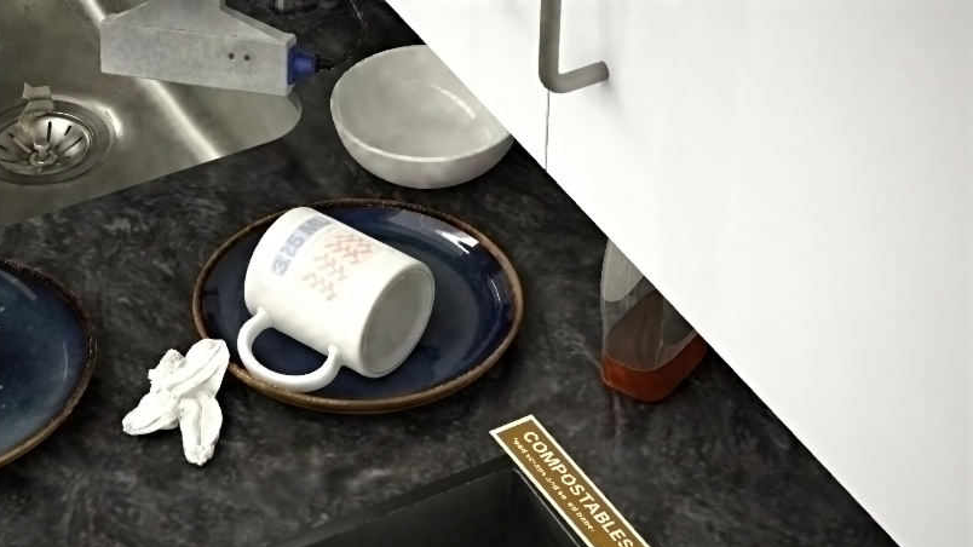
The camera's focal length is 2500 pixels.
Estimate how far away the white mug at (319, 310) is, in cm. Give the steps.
True size ≈ 11.8 cm
Edge pixels: (246, 274), (409, 354)
Apparent size = √((409 − 246)² + (354 − 274)²) = 182 px
Distance = focal length × true size / apparent size = 2500 × 11.8 / 182 = 162.1 cm
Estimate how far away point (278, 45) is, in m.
1.654
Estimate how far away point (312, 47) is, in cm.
190.5
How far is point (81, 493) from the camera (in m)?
1.558
